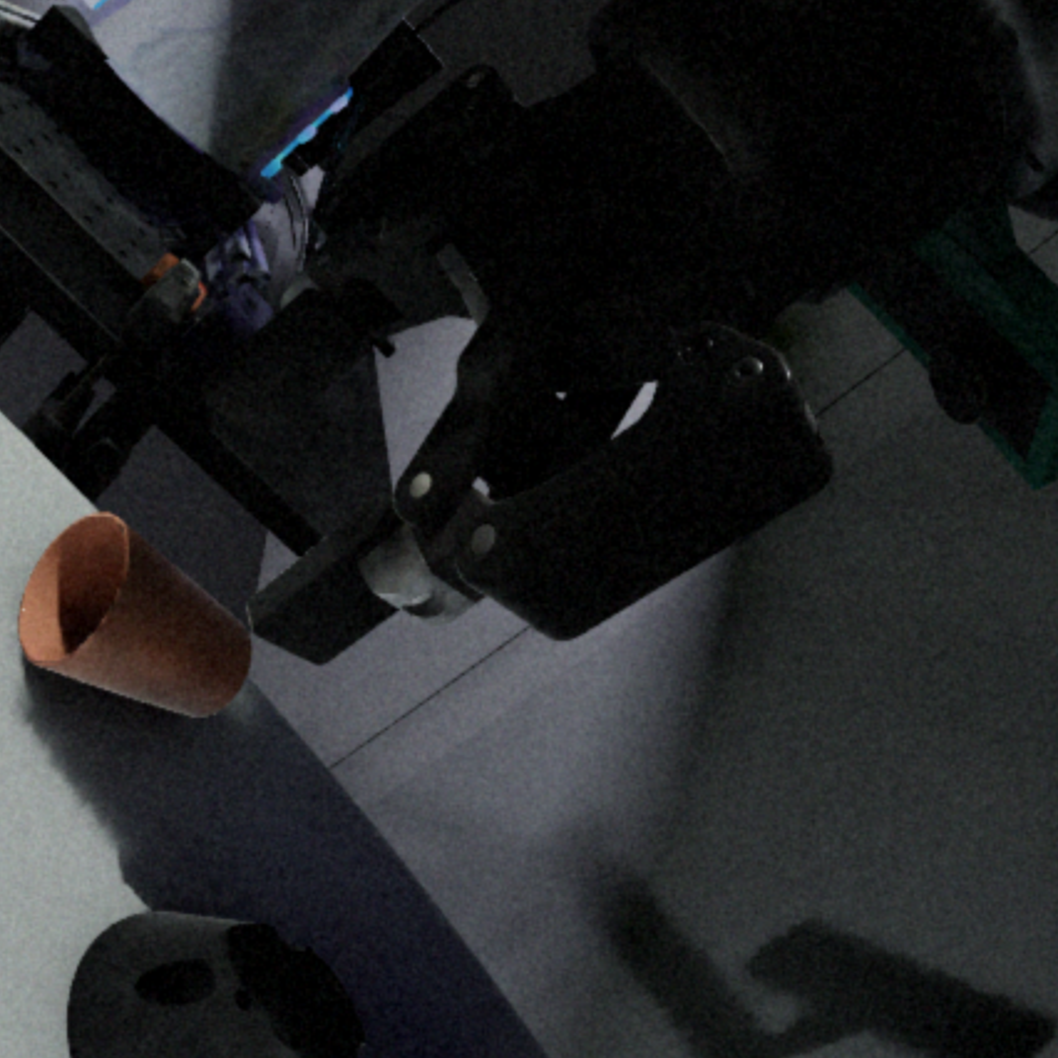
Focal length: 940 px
Tell me how wide the small orange cup is.
1) 3.6 centimeters 2) 7.5 centimeters
=> 1
What's the overall length of the small orange cup?
1) 6.2 centimeters 2) 10.8 centimeters
=> 1
What's the depth of the small orange cup in this frame?
1) 20.4 centimeters 2) 12.9 centimeters
=> 1
